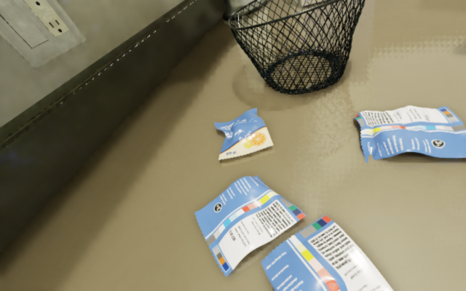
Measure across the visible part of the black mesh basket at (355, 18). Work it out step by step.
Physical size: about 14.4 cm
Edges: (240, 47), (351, 47)
Size in pixels = 351 - 240 = 111 px
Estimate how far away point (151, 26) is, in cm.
52.8
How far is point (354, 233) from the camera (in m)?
0.163
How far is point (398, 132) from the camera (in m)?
0.197
